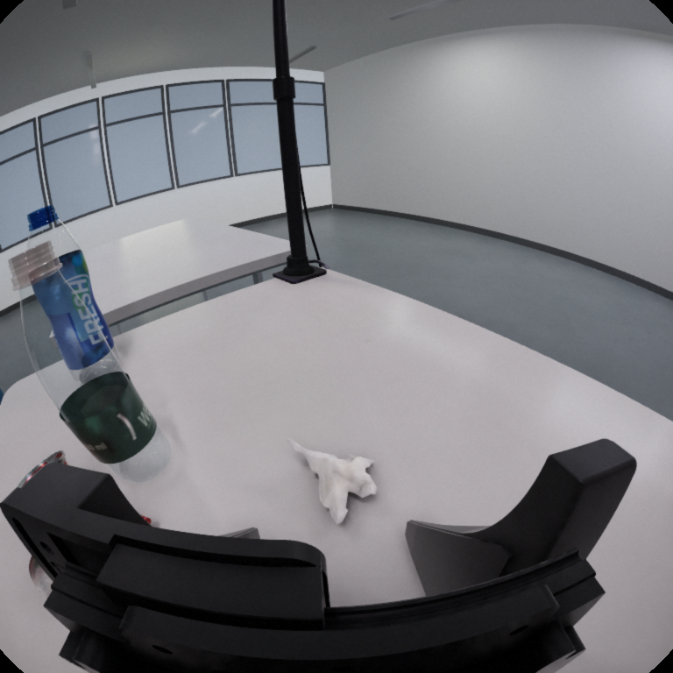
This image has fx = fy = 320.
- Give the depth of the clear plastic bottle at column 85, row 396 relative to the camera. Use a full sentence.
- From the viewpoint of this photo, the clear plastic bottle at column 85, row 396 is 0.138 m away.
- depth of the spot at pixel column 396, row 522
Use a full sentence.
- Looking through the camera, the spot at pixel column 396, row 522 is about 0.169 m away.
- Which lies at a shorter distance from the camera: the white table at column 116, row 270 or the crumpled white paper at column 327, row 466? Use a full sentence.
- In the depth comparison of the white table at column 116, row 270 and the crumpled white paper at column 327, row 466, the closer one is the crumpled white paper.
- So how far away from us is the spot at pixel column 62, row 452 in this picture? Use a full sentence.
- Measured from the camera, the spot at pixel column 62, row 452 is 0.155 m away.
- So how far away from us is the spot at pixel column 181, row 350 in this picture? Use a full sentence.
- Looking through the camera, the spot at pixel column 181, row 350 is about 0.357 m away.
- is the spot at pixel column 138, row 431 nearer to camera compared to the spot at pixel column 453, row 456
Yes or no?
- Yes
- Please tell me the depth of the spot at pixel column 66, row 267 as seen from the camera. Use a full sentence.
- The spot at pixel column 66, row 267 appears at a camera distance of 0.237 m.
- Estimate the camera's range to the spot at pixel column 441, row 423. Use a full sentence.
- In camera coordinates, the spot at pixel column 441, row 423 has a depth of 0.238 m.
